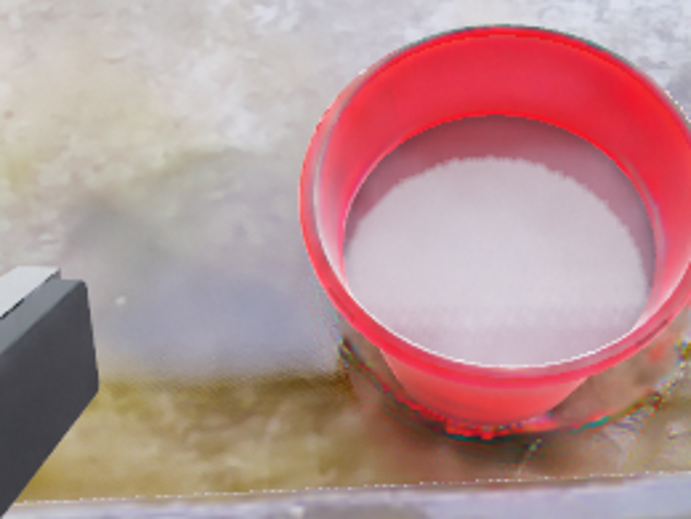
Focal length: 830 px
The depth of the red bucket at pixel column 426, row 222 is 701 millimeters.
The surface at column 392, row 134 lies at roughly 725 millimeters from the camera.
Looking through the camera, the surface at column 511, row 176 is about 713 millimeters away.
The estimated depth of the surface at column 471, row 347 from the camera is 644 millimeters.
The depth of the surface at column 671, row 243 is 633 millimeters.
In camera coordinates, the surface at column 607, row 195 has a depth of 695 millimeters.
In camera coordinates, the surface at column 615, row 81 has a depth of 659 millimeters.
The vector from the red bucket at pixel column 426, row 222 to the surface at column 671, row 243 has a length of 200 millimeters.
